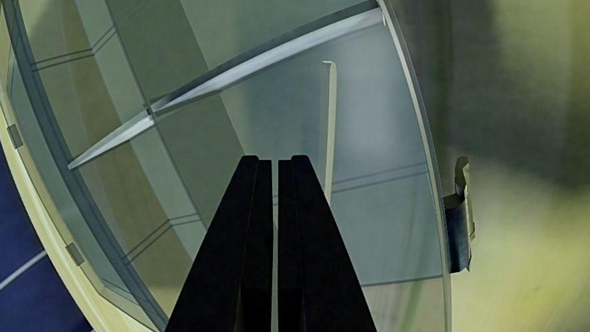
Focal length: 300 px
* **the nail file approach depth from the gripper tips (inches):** 0.6
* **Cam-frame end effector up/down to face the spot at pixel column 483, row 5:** up
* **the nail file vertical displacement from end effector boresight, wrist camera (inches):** up by 0.2
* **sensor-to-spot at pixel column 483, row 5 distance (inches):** 2.4
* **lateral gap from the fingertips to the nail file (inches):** right by 0.6
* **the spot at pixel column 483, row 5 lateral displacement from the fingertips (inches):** right by 2.4
